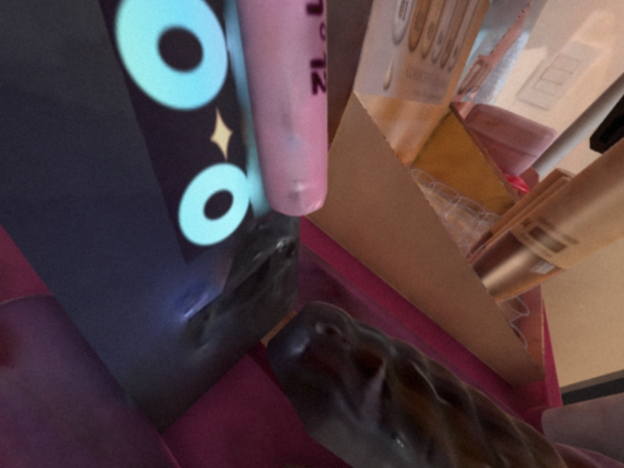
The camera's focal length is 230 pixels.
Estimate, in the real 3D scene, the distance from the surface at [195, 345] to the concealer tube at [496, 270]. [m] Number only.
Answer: 0.139
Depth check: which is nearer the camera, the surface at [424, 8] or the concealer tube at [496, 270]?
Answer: concealer tube at [496, 270]
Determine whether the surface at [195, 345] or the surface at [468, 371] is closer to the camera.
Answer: surface at [195, 345]
